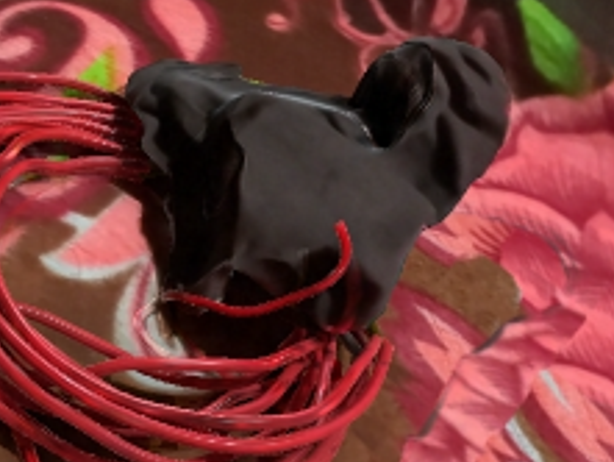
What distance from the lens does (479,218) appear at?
66.5 cm

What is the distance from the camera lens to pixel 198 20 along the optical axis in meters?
0.684

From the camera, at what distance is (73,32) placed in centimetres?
62.3

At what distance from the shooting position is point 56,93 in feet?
1.904

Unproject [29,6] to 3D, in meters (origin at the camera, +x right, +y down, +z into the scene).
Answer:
(-0.142, -0.115, 0.622)

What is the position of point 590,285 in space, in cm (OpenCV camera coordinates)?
(14.6, 3.0, 66.6)

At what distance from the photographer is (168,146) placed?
1.771 ft

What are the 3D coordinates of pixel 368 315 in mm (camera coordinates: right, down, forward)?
(23, 33, 474)

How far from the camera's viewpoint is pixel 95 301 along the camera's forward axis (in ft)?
1.611

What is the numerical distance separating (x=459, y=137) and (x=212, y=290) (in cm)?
12.8

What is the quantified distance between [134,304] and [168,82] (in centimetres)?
11.3

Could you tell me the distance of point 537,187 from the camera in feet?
2.333

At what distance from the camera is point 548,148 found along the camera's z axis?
0.731 meters

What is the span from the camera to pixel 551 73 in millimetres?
744
